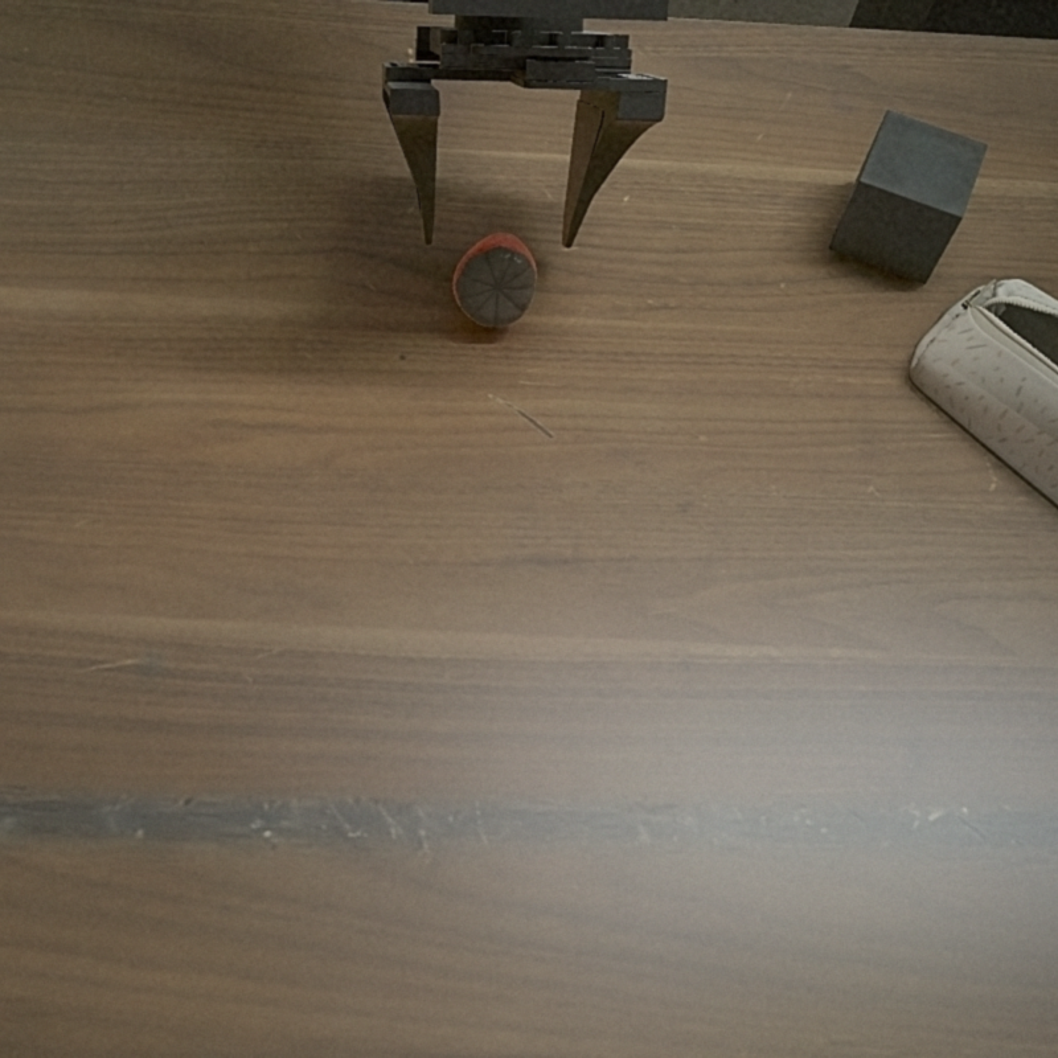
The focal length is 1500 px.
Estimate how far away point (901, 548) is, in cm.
69.1
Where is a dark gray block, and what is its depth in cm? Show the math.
Position in the image: (902, 160)
Edge pixels: (882, 268), (935, 125)
Apparent size = √((935 - 882)² + (268 - 125)²) = 153 px
True size ≈ 7.3 cm
Depth = focal length · true size / apparent size = 1500 · 7.3 / 153 = 71.6 cm
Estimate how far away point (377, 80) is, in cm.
81.5
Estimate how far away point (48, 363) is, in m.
0.72
